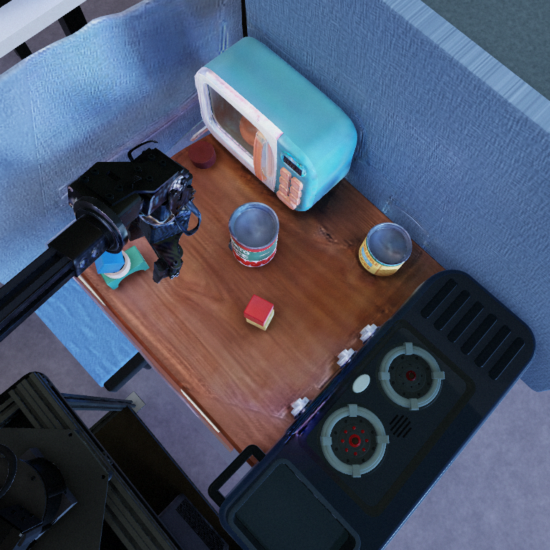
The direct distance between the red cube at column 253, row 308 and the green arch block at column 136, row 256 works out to 19 centimetres.
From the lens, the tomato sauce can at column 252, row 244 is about 64 centimetres away.
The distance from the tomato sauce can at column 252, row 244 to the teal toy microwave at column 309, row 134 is 16 centimetres.
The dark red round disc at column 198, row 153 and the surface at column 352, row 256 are 29 centimetres apart.
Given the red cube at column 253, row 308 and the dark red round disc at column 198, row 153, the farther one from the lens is the dark red round disc.
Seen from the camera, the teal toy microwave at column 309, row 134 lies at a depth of 60 centimetres.
